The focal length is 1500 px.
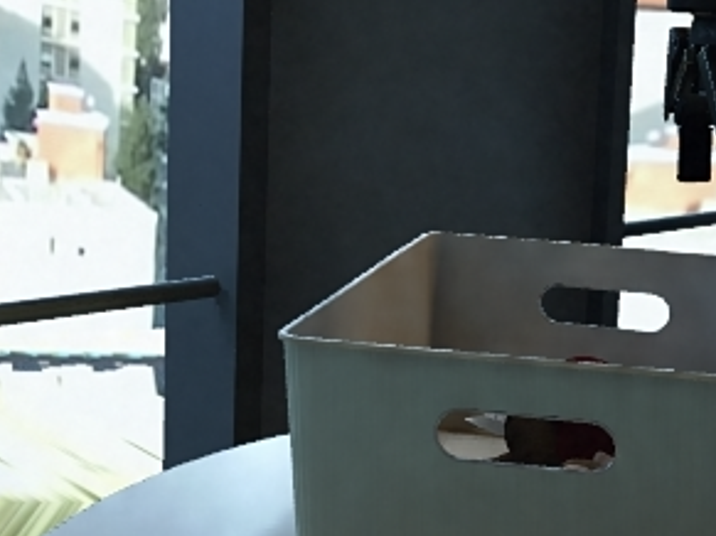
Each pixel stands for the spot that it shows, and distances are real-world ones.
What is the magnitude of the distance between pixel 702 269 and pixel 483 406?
0.378 metres

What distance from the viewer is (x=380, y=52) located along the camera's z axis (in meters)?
2.646

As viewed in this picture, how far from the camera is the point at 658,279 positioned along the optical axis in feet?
3.757

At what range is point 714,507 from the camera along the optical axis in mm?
794

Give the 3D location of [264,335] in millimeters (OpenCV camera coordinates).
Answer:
(-159, 115, 2565)

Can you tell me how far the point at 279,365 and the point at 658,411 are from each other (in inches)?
72.23

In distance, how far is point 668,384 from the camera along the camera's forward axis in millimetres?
785

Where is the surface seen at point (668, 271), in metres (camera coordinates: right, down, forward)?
(0.238, 0.003, 1.142)

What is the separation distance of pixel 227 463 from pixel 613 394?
0.404 metres

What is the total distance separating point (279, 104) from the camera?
2.507m

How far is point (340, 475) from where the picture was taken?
33.60 inches

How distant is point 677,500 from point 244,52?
1.694 meters

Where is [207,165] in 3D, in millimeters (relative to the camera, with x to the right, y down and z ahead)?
(-248, -169, 2480)

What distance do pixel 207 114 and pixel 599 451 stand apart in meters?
1.564

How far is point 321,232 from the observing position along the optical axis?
103.01 inches

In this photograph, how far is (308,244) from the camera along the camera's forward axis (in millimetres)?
2601

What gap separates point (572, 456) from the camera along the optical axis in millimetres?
1006
